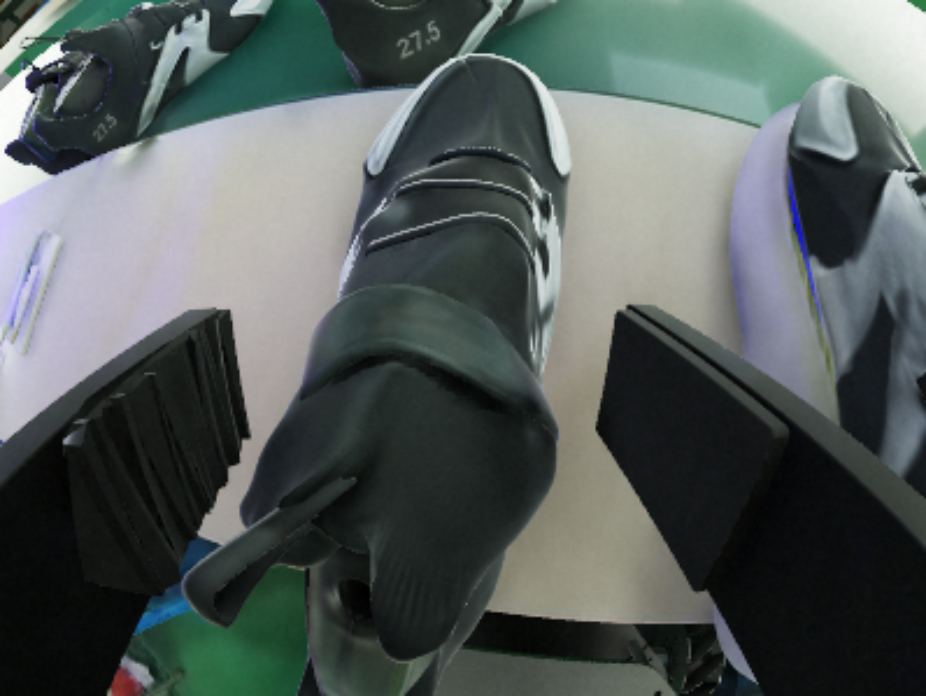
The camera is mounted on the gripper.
**Operator here: in the gripper camera, should I jog up or down to aim at point (710, 80)? Use a full sentence.**
In the camera picture, the jaws need to travel toward point (710, 80) by going up.

**Alignment to point (208, 52), two components please: lateral and vertical. Use a full sentence.**
The horizontal and vertical correction to target point (208, 52) is 181 mm to the left and 180 mm up.

**Must the jaws be moved left so they line up with point (710, 80)?**
No.

**Still short of point (457, 138) after the jaws advance 100 mm straight ahead?**
No.

**tell me up or down in the wrist image to point at point (457, 138)
Use a full sentence.**
In image space, the end effector points at point (457, 138) after moving up.

